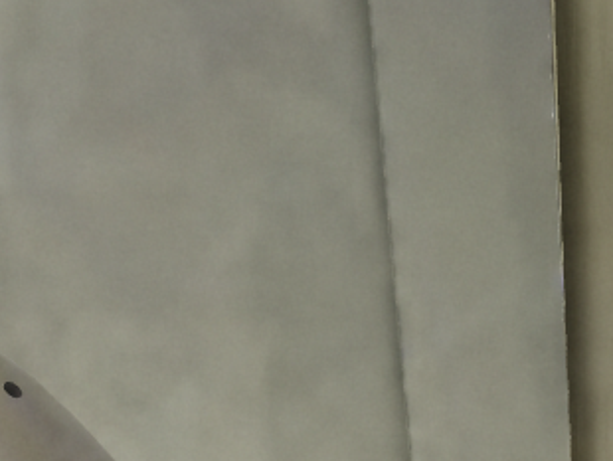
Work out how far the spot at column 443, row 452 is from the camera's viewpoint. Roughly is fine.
Around 96 cm
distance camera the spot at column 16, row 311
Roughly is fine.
Around 94 cm
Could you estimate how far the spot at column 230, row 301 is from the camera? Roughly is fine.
Around 93 cm
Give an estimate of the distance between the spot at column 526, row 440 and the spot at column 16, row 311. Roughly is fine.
Around 18 cm
